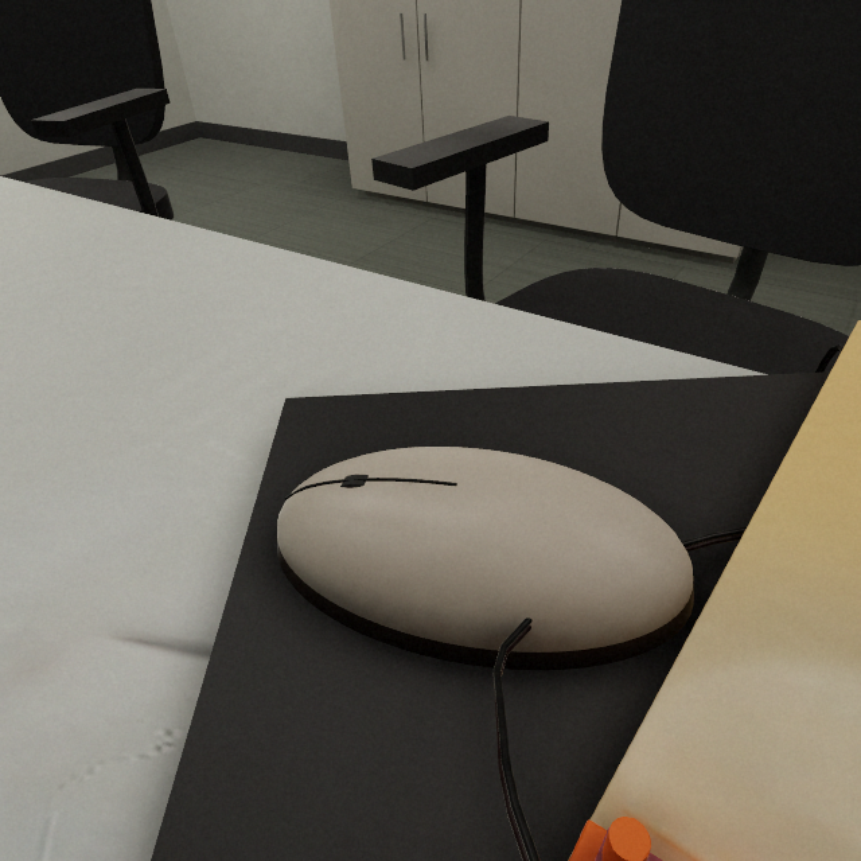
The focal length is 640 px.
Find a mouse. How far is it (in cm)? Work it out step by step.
Location: (429, 529)
Opposite edges: (277, 532), (692, 584)
Size in the image = sqrt((692 - 277)^2 + (584 - 532)^2) = 418 px
Actual size ≈ 10.7 cm
Depth = focal length * actual size / size in the image = 640 * 10.7 / 418 = 16.4 cm
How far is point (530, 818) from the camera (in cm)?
12.7
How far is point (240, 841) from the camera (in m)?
0.126
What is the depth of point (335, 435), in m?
0.228
